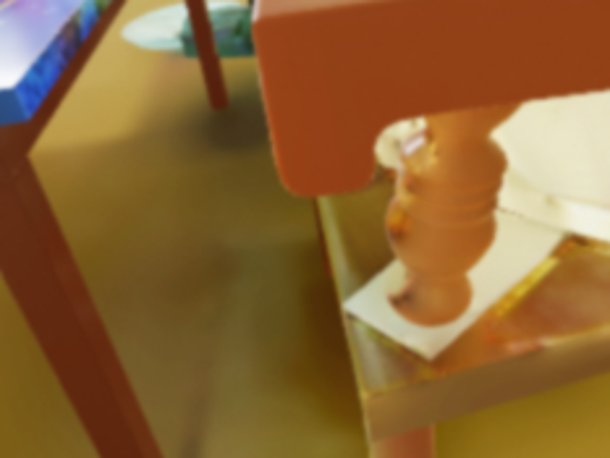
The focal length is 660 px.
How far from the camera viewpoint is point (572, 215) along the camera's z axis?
518mm

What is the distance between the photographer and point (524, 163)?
0.546 m

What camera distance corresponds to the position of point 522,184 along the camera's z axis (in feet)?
1.780

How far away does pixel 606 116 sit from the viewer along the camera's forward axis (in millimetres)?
508

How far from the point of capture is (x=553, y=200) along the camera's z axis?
1.714ft

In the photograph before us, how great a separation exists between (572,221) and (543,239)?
27mm

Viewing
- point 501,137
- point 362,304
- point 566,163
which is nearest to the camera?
point 362,304

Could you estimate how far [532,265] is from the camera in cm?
49.5

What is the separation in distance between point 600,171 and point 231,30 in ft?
4.899

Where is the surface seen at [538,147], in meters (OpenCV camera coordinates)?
(0.192, -0.065, 0.541)

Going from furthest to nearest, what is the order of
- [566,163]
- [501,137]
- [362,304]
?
1. [501,137]
2. [566,163]
3. [362,304]

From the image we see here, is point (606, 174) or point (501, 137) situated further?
point (501, 137)

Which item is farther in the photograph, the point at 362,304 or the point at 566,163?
the point at 566,163

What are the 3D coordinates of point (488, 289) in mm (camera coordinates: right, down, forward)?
(136, 45, 481)

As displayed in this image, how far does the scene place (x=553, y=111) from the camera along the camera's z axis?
54.0cm

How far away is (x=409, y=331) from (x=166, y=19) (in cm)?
190.3

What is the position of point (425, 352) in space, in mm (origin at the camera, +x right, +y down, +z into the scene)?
(82, 84, 439)

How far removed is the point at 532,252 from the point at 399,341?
13.8 cm

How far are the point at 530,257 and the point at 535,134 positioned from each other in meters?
0.109

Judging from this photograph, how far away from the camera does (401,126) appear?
0.639m

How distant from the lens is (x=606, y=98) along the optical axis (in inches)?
20.06

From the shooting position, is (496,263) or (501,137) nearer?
(496,263)

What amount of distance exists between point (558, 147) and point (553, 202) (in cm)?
4.5
